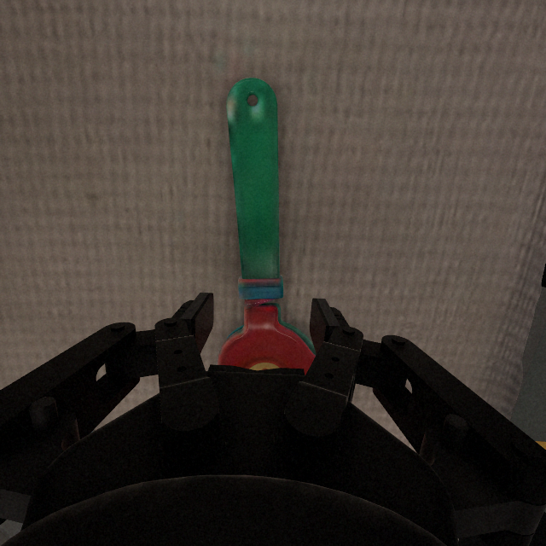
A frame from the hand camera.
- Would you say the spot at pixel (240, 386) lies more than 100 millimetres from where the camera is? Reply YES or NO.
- NO.
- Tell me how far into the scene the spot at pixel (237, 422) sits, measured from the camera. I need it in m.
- 0.066 metres.
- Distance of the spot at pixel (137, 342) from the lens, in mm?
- 105 millimetres.
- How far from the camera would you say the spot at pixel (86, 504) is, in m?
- 0.027 metres.
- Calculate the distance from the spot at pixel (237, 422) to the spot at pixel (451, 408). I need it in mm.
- 58 millimetres.
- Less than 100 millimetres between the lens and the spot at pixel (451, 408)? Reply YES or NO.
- YES.
